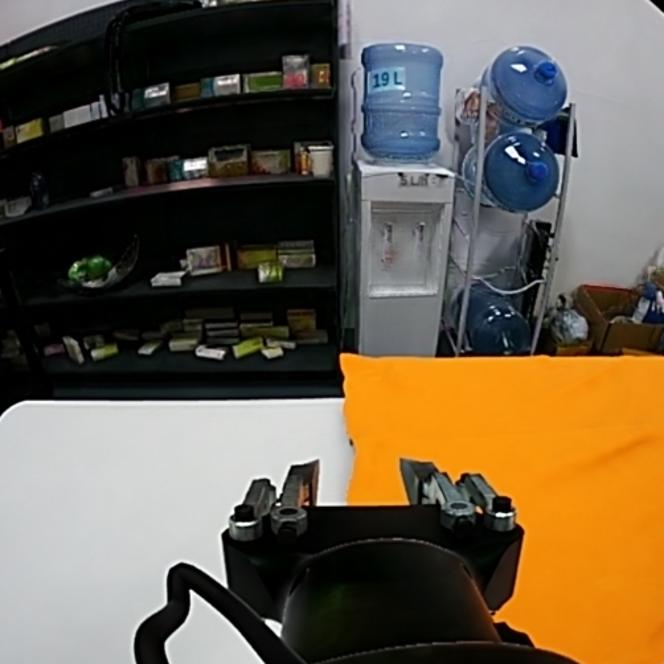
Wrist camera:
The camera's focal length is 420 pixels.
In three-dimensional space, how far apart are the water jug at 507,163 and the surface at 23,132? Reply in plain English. Best guess: 1821 millimetres.
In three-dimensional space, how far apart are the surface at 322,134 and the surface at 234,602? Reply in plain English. Best guess: 1708 millimetres.
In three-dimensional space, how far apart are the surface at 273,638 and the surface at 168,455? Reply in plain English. Best guess: 324 millimetres.
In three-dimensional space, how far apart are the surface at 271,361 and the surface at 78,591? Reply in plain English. Best guess: 1495 millimetres.
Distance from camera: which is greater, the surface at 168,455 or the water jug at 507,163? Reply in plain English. The water jug at 507,163 sits farther back.
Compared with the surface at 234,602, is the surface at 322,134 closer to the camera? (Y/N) N
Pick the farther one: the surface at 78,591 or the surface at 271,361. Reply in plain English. That would be the surface at 271,361.
